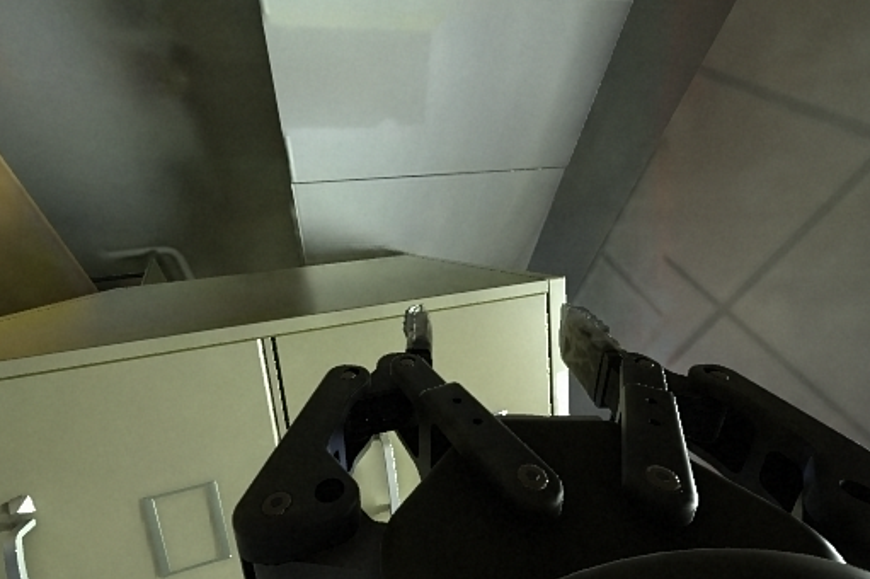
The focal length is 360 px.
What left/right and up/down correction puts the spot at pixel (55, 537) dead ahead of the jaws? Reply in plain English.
Roughly 36.1 centimeters left and 24.0 centimeters down.

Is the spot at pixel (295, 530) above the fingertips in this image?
No.

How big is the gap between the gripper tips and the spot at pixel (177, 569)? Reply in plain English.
Close to 41.4 centimeters.

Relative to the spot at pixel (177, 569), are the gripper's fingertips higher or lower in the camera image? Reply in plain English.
The gripper's fingertips are higher in the camera image.

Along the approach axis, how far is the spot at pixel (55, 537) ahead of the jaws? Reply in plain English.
6.4 centimeters or so.

